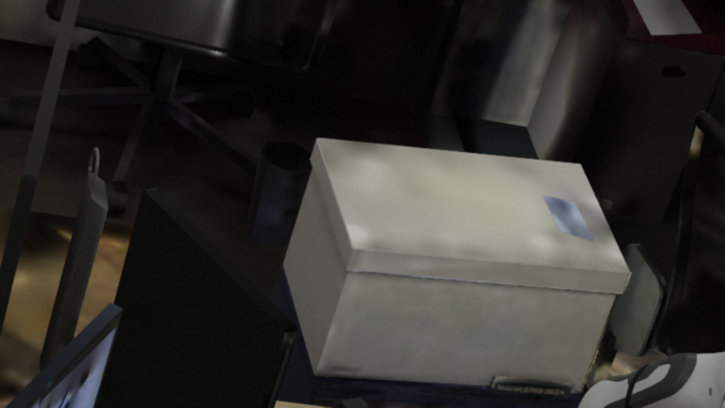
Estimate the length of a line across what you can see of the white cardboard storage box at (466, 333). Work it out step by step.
Real size: about 52.1 cm
Endpoints: (284, 260), (585, 382)
Size in pixels = sqrt((585 - 284)^2 + (382 - 260)^2) = 325 px
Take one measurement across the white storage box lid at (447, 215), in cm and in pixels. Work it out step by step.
Real size: about 47.7 cm
Endpoints: (323, 203), (611, 232)
Size in pixels = sqrt((611 - 323)^2 + (232 - 203)^2) = 289 px
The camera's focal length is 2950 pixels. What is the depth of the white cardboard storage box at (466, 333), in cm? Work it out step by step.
Depth = focal length * real size / size in pixels = 2950 * 52.1 / 325 = 472.9 cm
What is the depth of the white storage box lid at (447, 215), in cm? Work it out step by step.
Depth = focal length * real size / size in pixels = 2950 * 47.7 / 289 = 486.9 cm
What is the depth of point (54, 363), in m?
3.553
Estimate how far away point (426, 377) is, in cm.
461.7
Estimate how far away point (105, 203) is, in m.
4.136
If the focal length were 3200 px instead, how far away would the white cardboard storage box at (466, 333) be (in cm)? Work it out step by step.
Depth = focal length * real size / size in pixels = 3200 * 52.1 / 325 = 513.0 cm
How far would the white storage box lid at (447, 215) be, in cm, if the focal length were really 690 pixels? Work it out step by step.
Depth = focal length * real size / size in pixels = 690 * 47.7 / 289 = 113.9 cm
